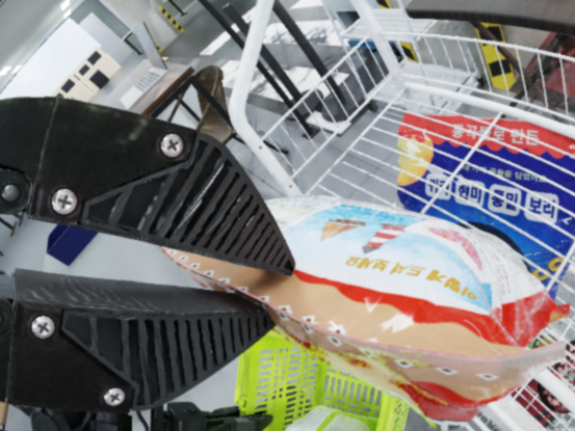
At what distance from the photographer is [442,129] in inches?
18.93

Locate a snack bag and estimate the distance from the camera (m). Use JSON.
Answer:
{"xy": [438, 342], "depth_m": 0.074}

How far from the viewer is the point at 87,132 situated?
6.3cm

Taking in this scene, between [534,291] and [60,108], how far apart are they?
0.19m

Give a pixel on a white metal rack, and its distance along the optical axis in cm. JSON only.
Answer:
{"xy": [397, 18], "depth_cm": 168.0}

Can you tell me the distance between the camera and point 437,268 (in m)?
0.09

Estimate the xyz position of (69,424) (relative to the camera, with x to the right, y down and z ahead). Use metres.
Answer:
(-0.303, 0.296, 0.419)

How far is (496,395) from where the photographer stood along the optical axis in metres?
0.07

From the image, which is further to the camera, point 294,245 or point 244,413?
point 244,413

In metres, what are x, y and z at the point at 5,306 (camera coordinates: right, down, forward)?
(-0.052, 0.016, 0.056)

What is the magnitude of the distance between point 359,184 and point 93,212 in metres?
1.82

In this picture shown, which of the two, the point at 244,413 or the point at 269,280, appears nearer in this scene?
the point at 269,280

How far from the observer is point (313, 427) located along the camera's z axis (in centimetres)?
53.7

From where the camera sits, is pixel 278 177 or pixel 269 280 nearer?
pixel 269 280

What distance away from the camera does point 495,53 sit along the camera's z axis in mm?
1547

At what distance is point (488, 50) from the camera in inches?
61.86

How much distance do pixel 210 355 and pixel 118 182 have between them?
0.164ft

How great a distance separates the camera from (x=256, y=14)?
40.9 centimetres

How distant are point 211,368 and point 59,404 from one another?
40 mm
